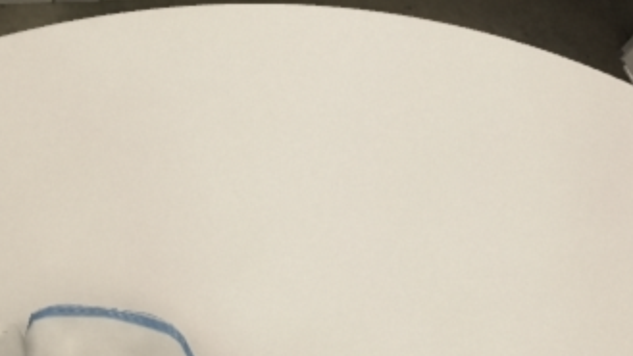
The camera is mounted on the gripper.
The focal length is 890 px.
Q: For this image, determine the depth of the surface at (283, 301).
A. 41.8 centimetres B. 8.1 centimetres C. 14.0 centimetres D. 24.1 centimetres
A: A.
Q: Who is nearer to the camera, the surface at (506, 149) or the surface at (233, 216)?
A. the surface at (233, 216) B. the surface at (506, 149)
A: A.
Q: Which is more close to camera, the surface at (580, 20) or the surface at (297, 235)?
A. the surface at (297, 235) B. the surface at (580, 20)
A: A.
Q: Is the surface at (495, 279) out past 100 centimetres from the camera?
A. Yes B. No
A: B.
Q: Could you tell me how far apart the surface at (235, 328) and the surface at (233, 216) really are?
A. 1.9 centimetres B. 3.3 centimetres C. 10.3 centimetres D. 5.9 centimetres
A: D.
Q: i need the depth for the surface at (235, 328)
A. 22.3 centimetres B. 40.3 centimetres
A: B.
